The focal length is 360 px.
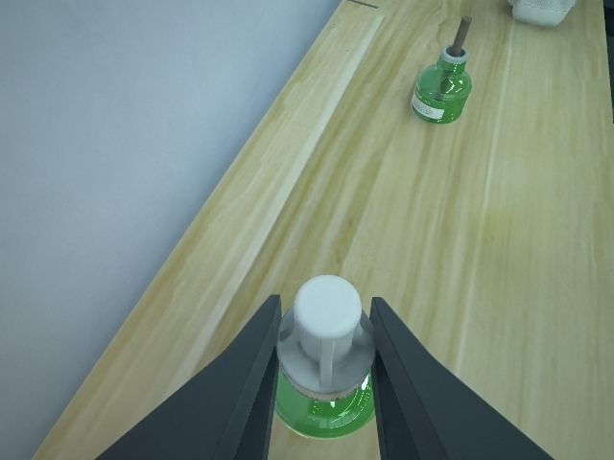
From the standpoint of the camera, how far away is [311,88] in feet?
1.164

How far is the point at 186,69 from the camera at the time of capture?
0.820 feet

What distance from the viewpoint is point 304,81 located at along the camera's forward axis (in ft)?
1.184

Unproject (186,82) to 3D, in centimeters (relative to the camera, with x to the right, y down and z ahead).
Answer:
(-8.6, -10.5, 25.5)

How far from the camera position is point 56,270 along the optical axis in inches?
7.59

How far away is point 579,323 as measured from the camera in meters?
0.226

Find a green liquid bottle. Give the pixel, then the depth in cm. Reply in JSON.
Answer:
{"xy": [436, 95], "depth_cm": 30.1}

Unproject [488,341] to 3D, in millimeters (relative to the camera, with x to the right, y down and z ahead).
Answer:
(112, 69, 221)

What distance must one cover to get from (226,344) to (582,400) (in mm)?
208

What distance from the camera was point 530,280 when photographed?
0.794 feet

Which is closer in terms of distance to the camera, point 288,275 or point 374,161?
point 288,275

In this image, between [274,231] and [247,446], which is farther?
[274,231]

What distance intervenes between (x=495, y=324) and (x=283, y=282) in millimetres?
139

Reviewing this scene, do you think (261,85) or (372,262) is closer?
(372,262)

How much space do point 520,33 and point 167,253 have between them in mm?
444

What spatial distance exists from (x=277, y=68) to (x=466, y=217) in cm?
27.5

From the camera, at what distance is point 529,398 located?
203mm

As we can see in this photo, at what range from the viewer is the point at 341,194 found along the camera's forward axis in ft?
0.931
